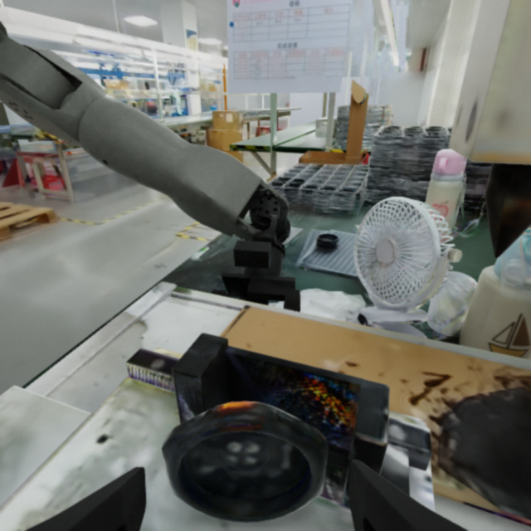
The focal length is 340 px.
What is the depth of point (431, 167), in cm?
99.7
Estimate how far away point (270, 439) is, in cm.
11.3
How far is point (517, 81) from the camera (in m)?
0.104
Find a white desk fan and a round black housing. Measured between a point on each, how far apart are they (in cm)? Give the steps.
White desk fan: pixel (389, 258), depth ≈ 46.1 cm
Round black housing: pixel (269, 455), depth ≈ 11.5 cm
Gap in the image plane ≈ 18.5 cm
Depth gap = 46.1 - 11.5 = 34.6 cm
Total distance = sqrt(gap in the image plane^2 + depth gap^2) = sqrt(18.5^2 + 34.6^2) = 39.2 cm
